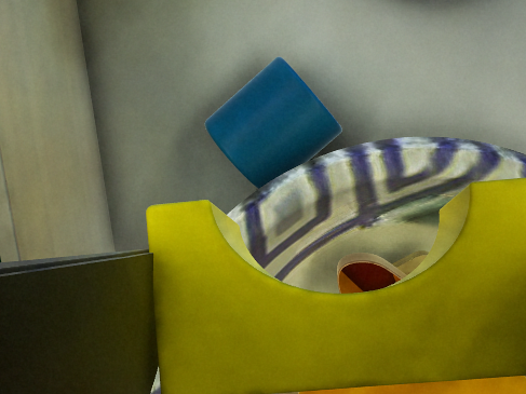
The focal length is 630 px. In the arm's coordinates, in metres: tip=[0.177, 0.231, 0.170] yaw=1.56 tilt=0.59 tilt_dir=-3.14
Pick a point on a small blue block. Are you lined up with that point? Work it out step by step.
Small blue block: at (270, 137)
Going straight down, the gripper lands at: (336, 215)
Error right in the picture ~ -0.017 m
Error up in the picture ~ 0.022 m
Picture right, in the arm's axes = (cos(yaw), sin(yaw)) = (cos(1.56), sin(1.56)) = (0.011, 1.000)
Picture up, in the arm's axes = (-sin(yaw), cos(yaw)) = (-1.000, 0.011)
Move = error right * picture right + error up * picture up = -0.017 * (0.011, 1.000) + 0.022 * (-1.000, 0.011) = (-0.022, -0.017) m
New position = tip + move = (0.177, 0.231) + (-0.022, -0.017) = (0.155, 0.214) m
Length of the move = sqrt((-0.022)**2 + (-0.017)**2) = 0.028 m
Lined up (within 0.02 m)? 0.028 >= 0.02, so no
